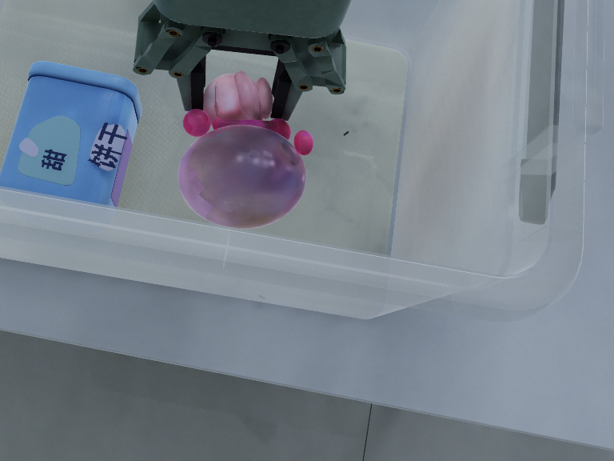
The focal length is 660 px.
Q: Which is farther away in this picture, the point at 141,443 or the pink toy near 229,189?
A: Between the point at 141,443 and the pink toy near 229,189, the greater distance from the camera belongs to the point at 141,443.
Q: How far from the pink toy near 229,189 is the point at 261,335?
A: Straight-line distance, the point at 261,335 to the pink toy near 229,189: 0.138 metres.
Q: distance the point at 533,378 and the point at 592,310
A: The point at 533,378 and the point at 592,310 are 0.074 metres apart.
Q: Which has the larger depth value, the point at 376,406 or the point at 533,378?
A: Given the point at 376,406 and the point at 533,378, the farther one from the lens is the point at 376,406.
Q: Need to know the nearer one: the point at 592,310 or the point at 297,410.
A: Out of the point at 592,310 and the point at 297,410, closest to the camera is the point at 592,310.
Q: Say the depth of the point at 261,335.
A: The camera is separated from the point at 261,335 by 0.477 metres.
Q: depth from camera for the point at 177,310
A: From the viewpoint of this photo, the point at 177,310 is 0.474 metres away.
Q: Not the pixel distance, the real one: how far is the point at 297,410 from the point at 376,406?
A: The direct distance between the point at 297,410 and the point at 376,406 works out to 0.143 metres.
